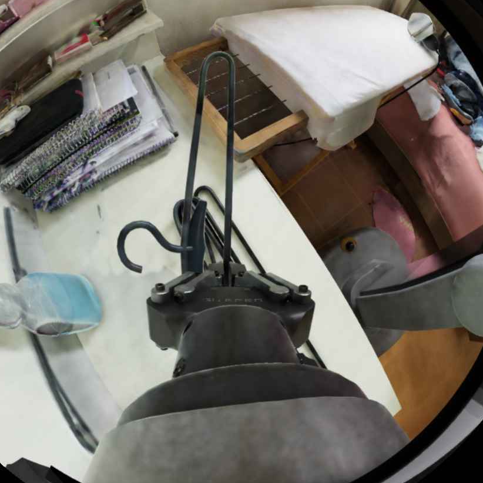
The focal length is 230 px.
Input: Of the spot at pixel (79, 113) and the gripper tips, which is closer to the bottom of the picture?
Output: the gripper tips
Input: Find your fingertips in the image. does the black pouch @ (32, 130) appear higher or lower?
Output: higher
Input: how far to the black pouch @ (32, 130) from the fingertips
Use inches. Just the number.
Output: 14.1
